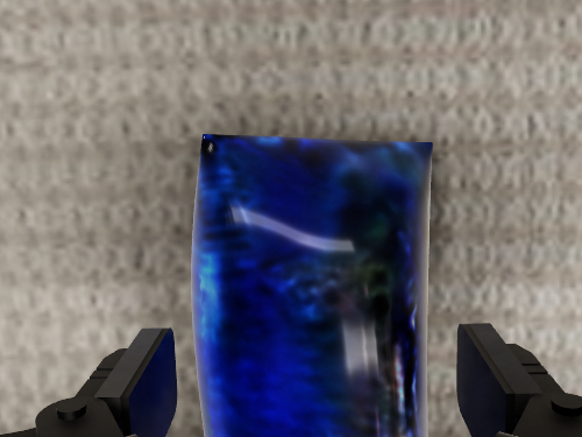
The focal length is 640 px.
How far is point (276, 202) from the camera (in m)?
0.14
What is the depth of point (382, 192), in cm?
14.3
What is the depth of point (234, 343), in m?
0.14
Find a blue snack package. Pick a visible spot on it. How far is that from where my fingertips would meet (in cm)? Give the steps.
Where the fingertips would meet: pixel (314, 362), depth ≈ 15.4 cm
Blue snack package: pixel (288, 366), depth ≈ 14.2 cm
Forward = object depth − fingertip depth = 14.2 − 15.4 = -1.2 cm
Right of the fingertips ≈ -0.7 cm
Down from the fingertips ≈ -0.3 cm
Straight-line distance = √(forward² + right² + down²) = √((-1.2)² + (-0.7)² + (-0.3)²) = 1.4 cm
